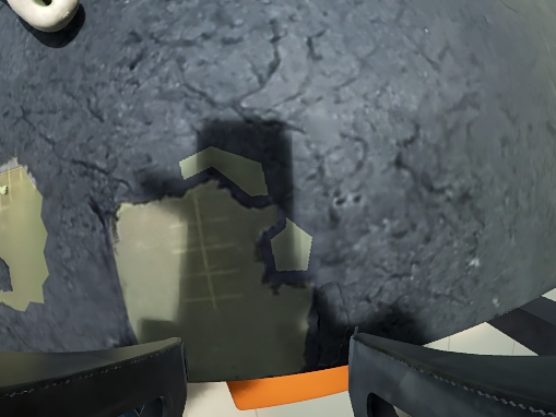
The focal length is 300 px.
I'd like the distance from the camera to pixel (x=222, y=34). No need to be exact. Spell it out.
Four inches

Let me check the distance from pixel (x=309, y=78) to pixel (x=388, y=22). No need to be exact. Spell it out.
Two inches

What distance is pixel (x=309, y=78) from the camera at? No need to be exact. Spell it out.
Four inches

